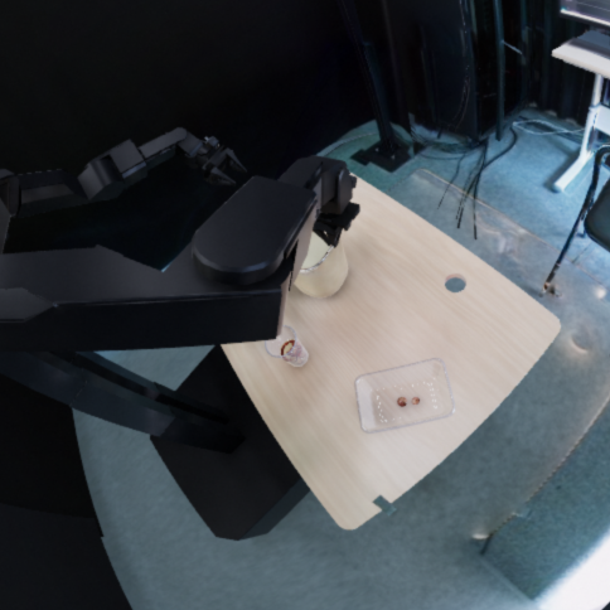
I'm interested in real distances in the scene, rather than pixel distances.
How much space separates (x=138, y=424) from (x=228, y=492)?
1.533ft

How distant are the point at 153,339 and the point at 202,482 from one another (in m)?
0.998

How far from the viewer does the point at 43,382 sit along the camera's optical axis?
48.9 centimetres

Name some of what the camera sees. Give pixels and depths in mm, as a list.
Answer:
- small cream bin (311, 282): 720 mm
- clear plastic food box (369, 393): 637 mm
- clear plastic cup (284, 344): 713 mm

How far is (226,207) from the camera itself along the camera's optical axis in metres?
0.311

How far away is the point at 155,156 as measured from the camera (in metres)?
0.810

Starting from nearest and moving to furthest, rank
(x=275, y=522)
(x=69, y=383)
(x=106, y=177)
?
(x=69, y=383)
(x=106, y=177)
(x=275, y=522)

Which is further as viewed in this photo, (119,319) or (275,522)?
(275,522)

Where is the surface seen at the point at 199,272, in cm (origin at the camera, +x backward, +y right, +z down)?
(-27.3, -8.9, -2.6)

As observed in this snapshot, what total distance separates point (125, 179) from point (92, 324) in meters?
0.706

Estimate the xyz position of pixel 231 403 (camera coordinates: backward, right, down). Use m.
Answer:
(-1.151, -0.267, 0.356)

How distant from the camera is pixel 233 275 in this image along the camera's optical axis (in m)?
0.257

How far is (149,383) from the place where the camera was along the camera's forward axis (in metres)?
0.831

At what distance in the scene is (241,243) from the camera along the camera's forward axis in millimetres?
275

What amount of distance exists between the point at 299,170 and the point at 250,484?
3.159 feet

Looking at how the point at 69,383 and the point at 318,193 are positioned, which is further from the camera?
the point at 69,383

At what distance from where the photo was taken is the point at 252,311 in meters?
0.282

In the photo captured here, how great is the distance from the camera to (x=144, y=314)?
25.3cm
